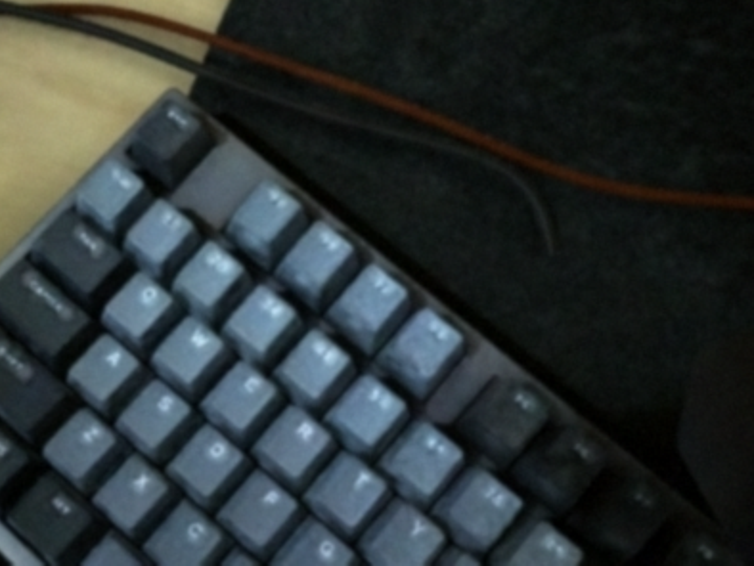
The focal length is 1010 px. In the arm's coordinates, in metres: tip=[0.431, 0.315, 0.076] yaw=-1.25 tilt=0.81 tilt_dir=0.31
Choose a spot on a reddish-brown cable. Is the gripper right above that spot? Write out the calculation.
Reddish-brown cable: at (678, 195)
Where the gripper would land: (266, 521)
Offset right in the picture ≈ 0.131 m
Offset up in the picture ≈ 0.103 m
Picture right, in the arm's axes = (cos(yaw), sin(yaw)) = (cos(-1.25), sin(-1.25)) = (0.315, -0.949)
Picture up, in the arm's axes = (-sin(yaw), cos(yaw)) = (0.949, 0.315)
Move = offset right * picture right + offset up * picture up = 0.131 * (0.315, -0.949) + 0.103 * (0.949, 0.315) = (0.139, -0.092) m
Goal = tip + move = (0.431, 0.315) + (0.139, -0.092) = (0.570, 0.223) m
Length of the move = sqrt(0.139^2 + (-0.092)^2) = 0.167 m
Lined up (within 0.02 m)? 0.167 >= 0.02, so no
